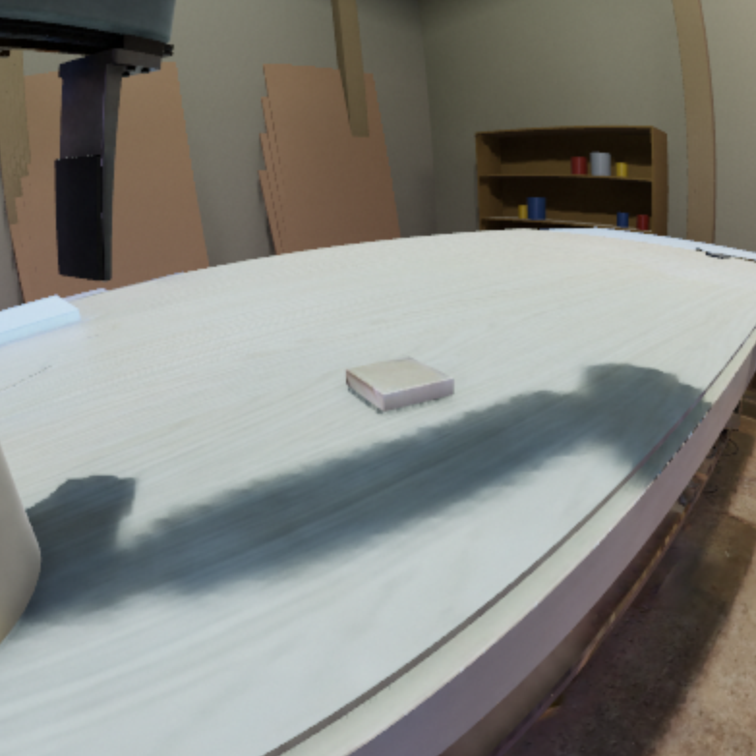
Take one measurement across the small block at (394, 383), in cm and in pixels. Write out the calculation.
True size ≈ 5.2 cm
Edge pixels: (356, 392), (446, 373)
Size in the image = sqrt((446 - 356)^2 + (392 - 373)^2) = 92 px
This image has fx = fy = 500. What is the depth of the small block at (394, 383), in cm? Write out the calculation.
Depth = focal length * true size / size in the image = 500 * 5.2 / 92 = 28.3 cm
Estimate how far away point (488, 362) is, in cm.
32.1
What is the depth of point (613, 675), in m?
1.024
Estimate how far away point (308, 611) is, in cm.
13.9
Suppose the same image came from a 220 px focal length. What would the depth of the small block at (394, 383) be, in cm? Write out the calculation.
Depth = focal length * true size / size in the image = 220 * 5.2 / 92 = 12.4 cm
